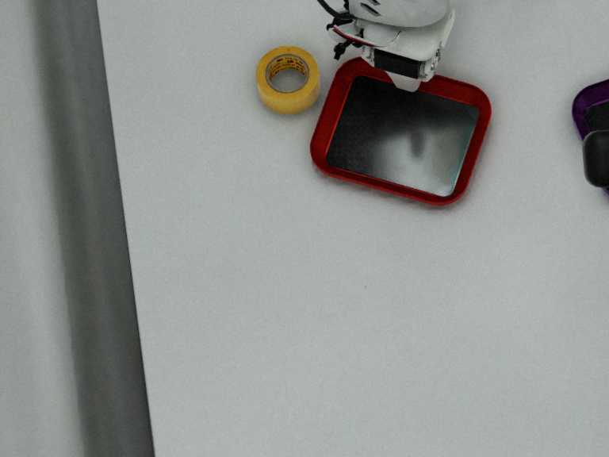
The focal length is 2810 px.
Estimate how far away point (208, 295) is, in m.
1.803
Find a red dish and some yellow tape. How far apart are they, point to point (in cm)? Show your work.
Red dish: at (378, 130), depth ≈ 184.5 cm
Yellow tape: at (308, 67), depth ≈ 185.2 cm
Offset in the image plane ≈ 6.2 cm
Depth offset = 185.2 - 184.5 = 0.7 cm
Total distance = sqrt(offset in the image plane^2 + depth offset^2) = sqrt(6.2^2 + 0.7^2) = 6.2 cm
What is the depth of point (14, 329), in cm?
151.2
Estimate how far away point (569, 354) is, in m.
1.777
